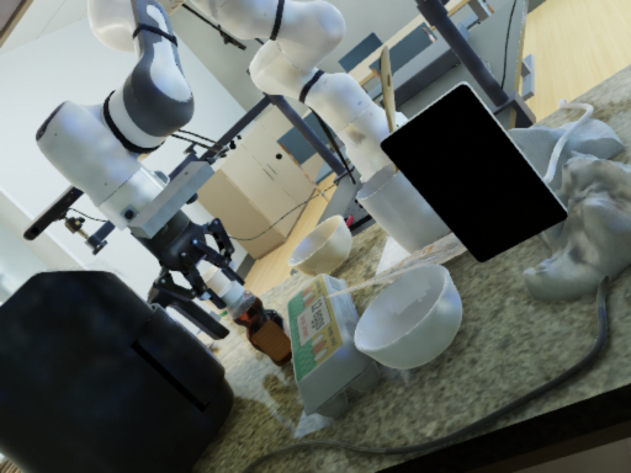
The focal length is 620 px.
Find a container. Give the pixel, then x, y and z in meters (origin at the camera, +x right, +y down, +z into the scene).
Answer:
[314,318], at (-0.001, 0.109, 0.823)

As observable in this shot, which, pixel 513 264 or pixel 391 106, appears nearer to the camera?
pixel 513 264

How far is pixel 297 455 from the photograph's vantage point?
2.381 ft

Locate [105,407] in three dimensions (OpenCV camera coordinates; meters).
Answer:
(-0.284, 0.231, 0.838)

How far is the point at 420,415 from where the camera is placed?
617 millimetres

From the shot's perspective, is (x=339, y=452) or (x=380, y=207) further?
(x=380, y=207)

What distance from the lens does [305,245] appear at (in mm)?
1180

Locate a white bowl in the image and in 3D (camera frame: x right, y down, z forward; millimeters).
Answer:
[387,328], at (86, 109, 735)

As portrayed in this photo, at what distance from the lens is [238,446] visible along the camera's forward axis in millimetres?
853

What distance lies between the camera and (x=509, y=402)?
54.2cm

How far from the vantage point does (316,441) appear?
2.314 feet

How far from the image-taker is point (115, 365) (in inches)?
33.66

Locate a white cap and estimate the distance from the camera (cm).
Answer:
(229,293), 91.2 cm

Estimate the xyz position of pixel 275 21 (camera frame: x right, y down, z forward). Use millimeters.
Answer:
(-81, -435, 1254)

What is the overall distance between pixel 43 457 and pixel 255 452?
27.6cm

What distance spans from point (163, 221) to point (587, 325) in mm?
511

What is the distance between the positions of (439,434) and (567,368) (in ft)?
0.434

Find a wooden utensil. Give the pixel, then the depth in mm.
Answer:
(390, 101), 816 mm

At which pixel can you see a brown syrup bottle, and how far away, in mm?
(247, 313), 918 mm

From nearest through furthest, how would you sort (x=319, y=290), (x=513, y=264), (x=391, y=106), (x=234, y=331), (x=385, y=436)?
(x=385, y=436), (x=513, y=264), (x=391, y=106), (x=319, y=290), (x=234, y=331)

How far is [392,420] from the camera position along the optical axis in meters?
0.644

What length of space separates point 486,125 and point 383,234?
0.704 m

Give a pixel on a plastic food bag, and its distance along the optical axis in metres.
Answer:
[438, 254], 0.715 metres
